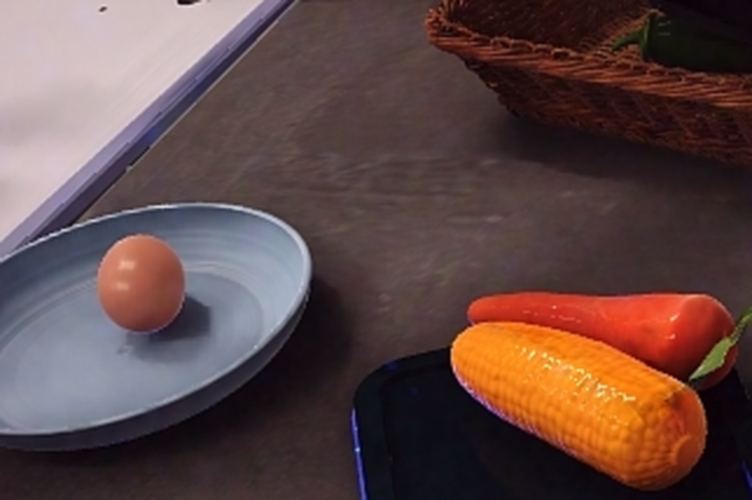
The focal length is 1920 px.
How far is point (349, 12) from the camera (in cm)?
123.0
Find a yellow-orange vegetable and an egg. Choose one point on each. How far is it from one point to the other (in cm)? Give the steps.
Yellow-orange vegetable: at (547, 403), depth ≈ 76.4 cm
Egg: at (157, 288), depth ≈ 91.5 cm
Difference in the image plane ≈ 18.2 cm
Depth difference = 91.5 − 76.4 = 15.1 cm
Straight-line distance = √(difference in the image plane² + depth difference²) = √(18.2² + 15.1²) = 23.6 cm
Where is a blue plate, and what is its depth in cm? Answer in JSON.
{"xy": [80, 386], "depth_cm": 91.4}
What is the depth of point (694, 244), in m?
0.91
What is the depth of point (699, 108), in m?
0.94
